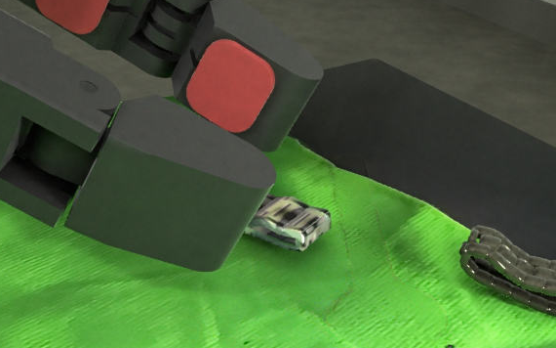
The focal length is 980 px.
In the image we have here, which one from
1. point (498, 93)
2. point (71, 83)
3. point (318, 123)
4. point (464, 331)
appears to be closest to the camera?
point (71, 83)

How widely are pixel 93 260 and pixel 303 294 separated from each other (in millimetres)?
77

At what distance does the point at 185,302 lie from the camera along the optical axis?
328 millimetres

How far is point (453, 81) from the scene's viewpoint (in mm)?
2243

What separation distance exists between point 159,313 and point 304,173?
0.112m

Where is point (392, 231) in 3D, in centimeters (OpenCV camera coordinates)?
(4.4, 2.2, 37.1)

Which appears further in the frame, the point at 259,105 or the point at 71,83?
the point at 259,105

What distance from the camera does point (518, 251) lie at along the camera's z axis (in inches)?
13.08

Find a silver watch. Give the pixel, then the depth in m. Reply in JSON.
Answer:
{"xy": [285, 227], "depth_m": 0.347}

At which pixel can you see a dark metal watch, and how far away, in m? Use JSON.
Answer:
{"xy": [552, 289], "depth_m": 0.317}

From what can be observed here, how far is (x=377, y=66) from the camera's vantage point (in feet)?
1.723

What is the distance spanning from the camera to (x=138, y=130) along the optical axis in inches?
11.64

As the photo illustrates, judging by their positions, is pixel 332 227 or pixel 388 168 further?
pixel 388 168

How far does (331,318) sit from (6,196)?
0.110m

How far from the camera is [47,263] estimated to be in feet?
1.143

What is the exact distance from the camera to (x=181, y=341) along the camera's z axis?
31.0 centimetres

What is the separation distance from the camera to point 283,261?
1.154ft

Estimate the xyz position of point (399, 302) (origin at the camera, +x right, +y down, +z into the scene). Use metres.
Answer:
(0.041, 0.043, 0.330)

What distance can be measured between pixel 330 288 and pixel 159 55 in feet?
0.424
